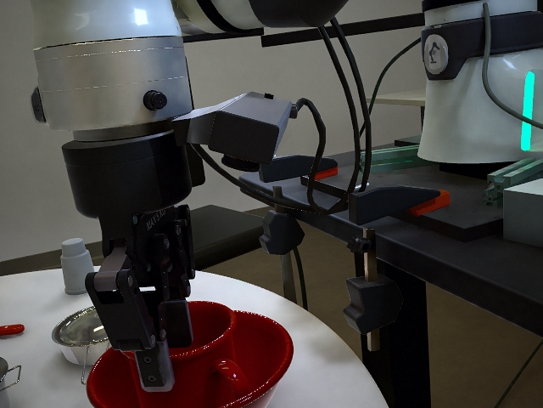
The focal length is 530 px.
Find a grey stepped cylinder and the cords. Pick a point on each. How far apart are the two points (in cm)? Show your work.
Grey stepped cylinder: at (73, 249), depth ≈ 71.6 cm
Cords: at (373, 98), depth ≈ 68.0 cm
Offset across the image ≈ 44.6 cm
Depth offset = 71.6 − 68.0 = 3.6 cm
Straight-line distance = √(offset across the image² + depth offset²) = √(44.6² + 3.6²) = 44.7 cm
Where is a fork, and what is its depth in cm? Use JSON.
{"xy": [9, 328], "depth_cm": 62.6}
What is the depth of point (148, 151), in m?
0.31
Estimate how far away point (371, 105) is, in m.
0.69
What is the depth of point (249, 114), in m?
0.28
